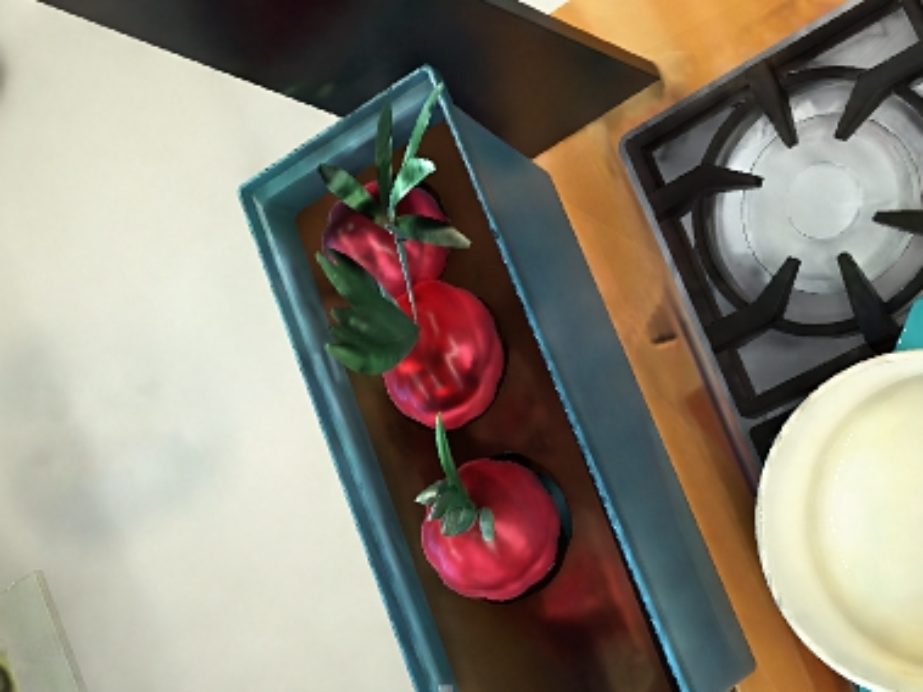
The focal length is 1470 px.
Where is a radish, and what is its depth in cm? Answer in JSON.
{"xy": [473, 520], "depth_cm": 50.4}
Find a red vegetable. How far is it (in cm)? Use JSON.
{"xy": [444, 344], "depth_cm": 53.1}
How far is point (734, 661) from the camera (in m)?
0.563
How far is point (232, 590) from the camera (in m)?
1.524
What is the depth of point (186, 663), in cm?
155.3
